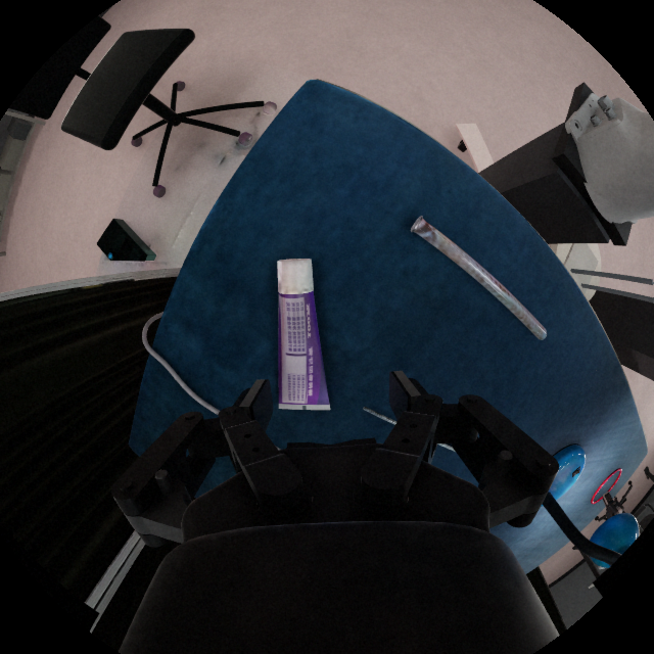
1. Distance of the office chair at (119, 113) from the lens in centimetres?
The office chair at (119, 113) sits about 41.1 centimetres away.
2. Please tell me the depth of the black case at (123, 247) as seen from the camera. Give it in centimetres.
Its depth is about 91.9 centimetres.
3. camera to the point at (111, 423) longer than camera to the white power strip cable at (200, 402)? True or false?
True.
4. What's the camera depth reading for the clear tube at (452, 251) in centimetres?
About 22.6 centimetres from the camera.
5. How far off is the clear tube at (452, 251) from the white power strip cable at (200, 402) in centimetres?
About 32.3 centimetres.
6. Where along the depth axis is the point at (206, 341), counting from the camera in centimetres?
It's roughly 28.0 centimetres from the lens.
